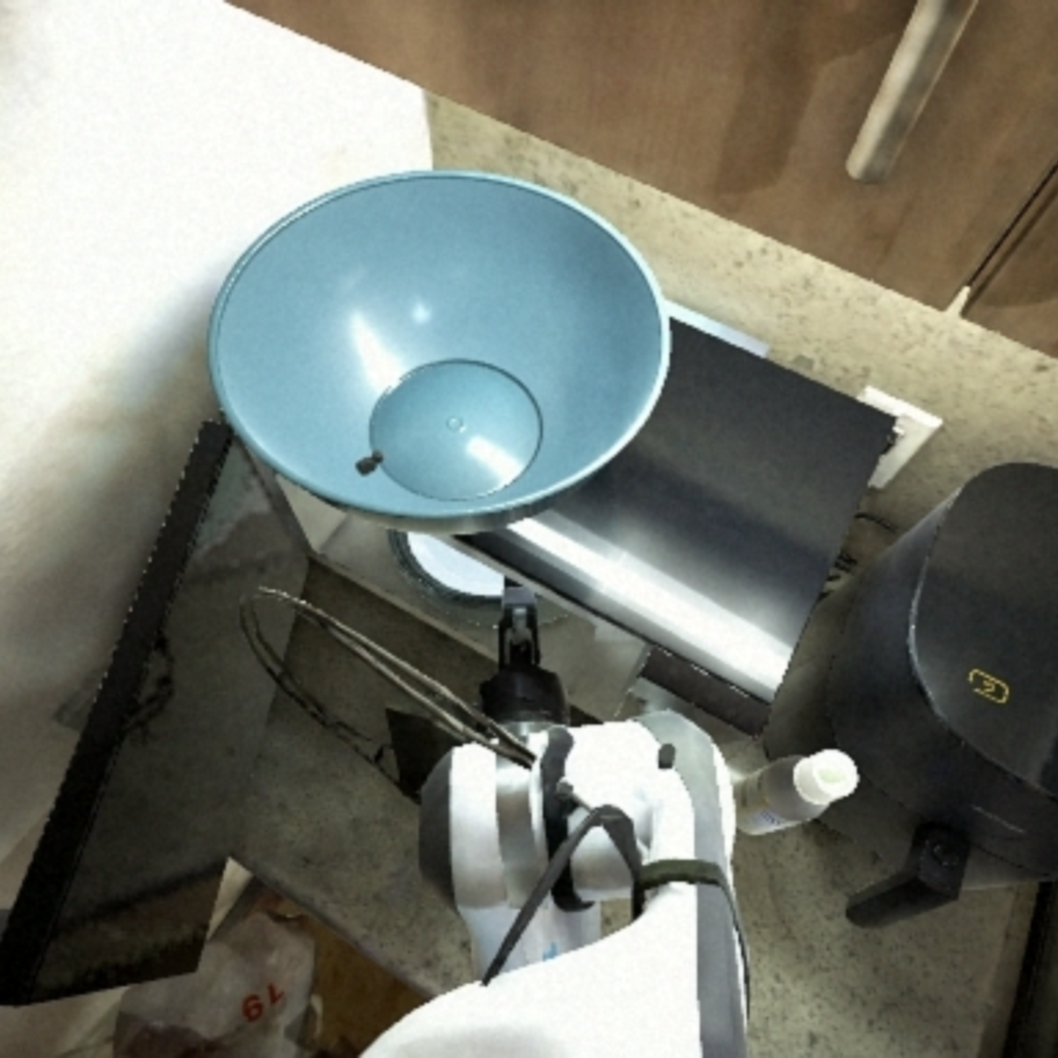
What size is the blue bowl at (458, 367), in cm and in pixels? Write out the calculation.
True size ≈ 29.8 cm
Opposite edges: (206, 352), (668, 352)
Size in pixels = 668 - 206 = 462 px
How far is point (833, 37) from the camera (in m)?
0.196
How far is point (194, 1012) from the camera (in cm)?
105.9
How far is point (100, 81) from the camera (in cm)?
40.1
